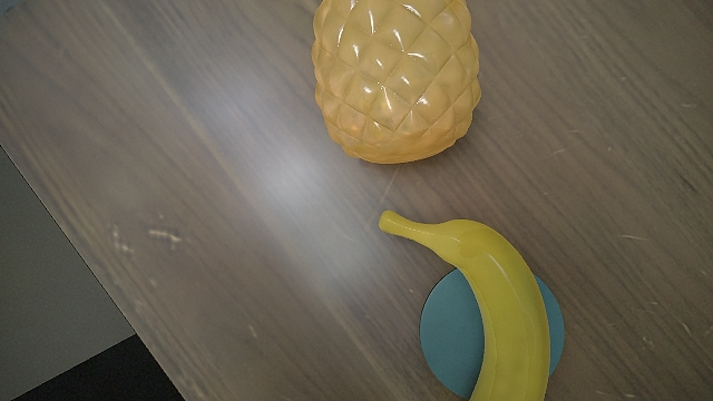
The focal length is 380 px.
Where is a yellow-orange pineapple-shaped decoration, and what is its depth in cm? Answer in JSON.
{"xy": [371, 70], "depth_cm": 16.2}
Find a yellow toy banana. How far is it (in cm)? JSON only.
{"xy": [507, 358], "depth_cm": 20.3}
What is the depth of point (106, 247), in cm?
24.8
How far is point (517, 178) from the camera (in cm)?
24.0
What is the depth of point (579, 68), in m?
0.240
